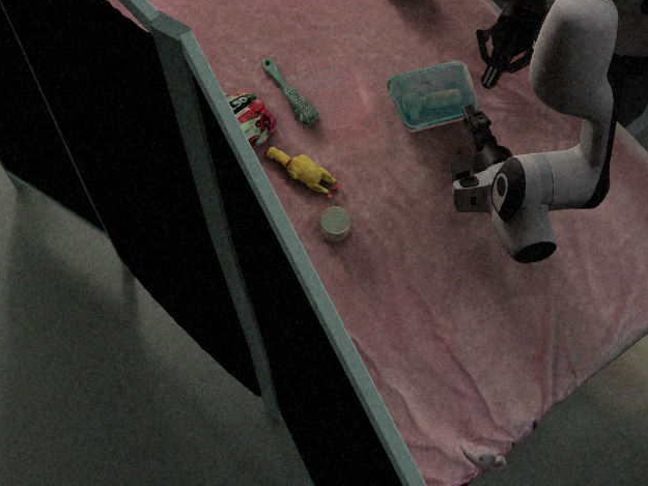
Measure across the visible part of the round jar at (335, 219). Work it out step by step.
True size ≈ 5.9 cm
Edge pixels: (335, 206), (335, 239)
Apparent size = 239 - 206 = 33 px
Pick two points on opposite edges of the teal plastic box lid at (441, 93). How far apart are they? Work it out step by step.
True size ≈ 15.1 cm
Edge pixels: (395, 105), (473, 85)
Apparent size = √((473 - 395)² + (105 - 85)²) = 81 px
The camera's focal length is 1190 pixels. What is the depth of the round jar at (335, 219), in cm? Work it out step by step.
Depth = focal length × true size / apparent size = 1190 × 5.9 / 33 = 212.8 cm
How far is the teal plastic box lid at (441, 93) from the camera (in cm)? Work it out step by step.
Depth = focal length × true size / apparent size = 1190 × 15.1 / 81 = 221.8 cm
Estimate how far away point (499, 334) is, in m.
2.06
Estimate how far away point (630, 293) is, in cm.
207.8
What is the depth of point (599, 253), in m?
2.11
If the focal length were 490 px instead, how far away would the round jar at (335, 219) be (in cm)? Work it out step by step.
Depth = focal length × true size / apparent size = 490 × 5.9 / 33 = 87.6 cm
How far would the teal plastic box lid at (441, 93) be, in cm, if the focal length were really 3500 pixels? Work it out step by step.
Depth = focal length × true size / apparent size = 3500 × 15.1 / 81 = 652.5 cm
